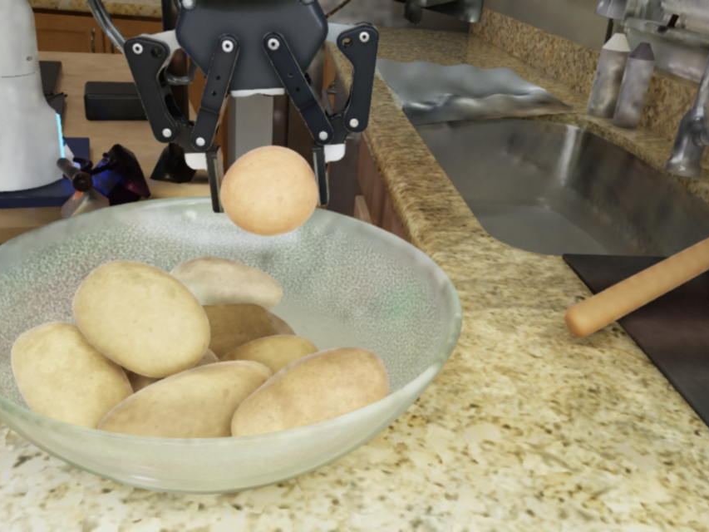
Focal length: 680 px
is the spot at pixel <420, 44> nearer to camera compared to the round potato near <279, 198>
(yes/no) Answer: no
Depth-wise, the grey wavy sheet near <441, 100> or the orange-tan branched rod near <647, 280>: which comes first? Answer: the orange-tan branched rod
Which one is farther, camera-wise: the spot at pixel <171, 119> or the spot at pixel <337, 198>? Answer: the spot at pixel <337, 198>
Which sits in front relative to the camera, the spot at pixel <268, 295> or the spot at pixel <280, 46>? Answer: the spot at pixel <280, 46>
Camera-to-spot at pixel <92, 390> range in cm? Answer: approx. 35.1cm
